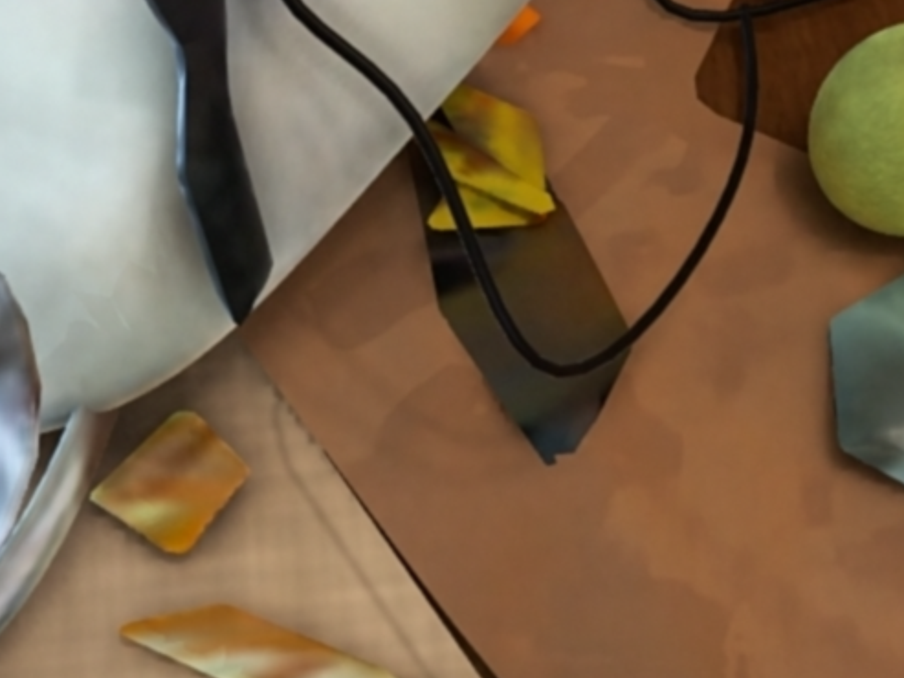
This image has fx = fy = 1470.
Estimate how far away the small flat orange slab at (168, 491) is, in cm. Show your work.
Actual size: about 3.4 cm
Endpoints: (133, 527), (221, 439)
Size in pixels = sqrt((221 - 133)^2 + (527 - 439)^2) = 124 px
Distance = focal length * actual size / size in pixels = 1470 * 3.4 / 124 = 40.3 cm
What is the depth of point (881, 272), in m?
0.45
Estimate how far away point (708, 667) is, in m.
0.39
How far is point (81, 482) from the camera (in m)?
0.40
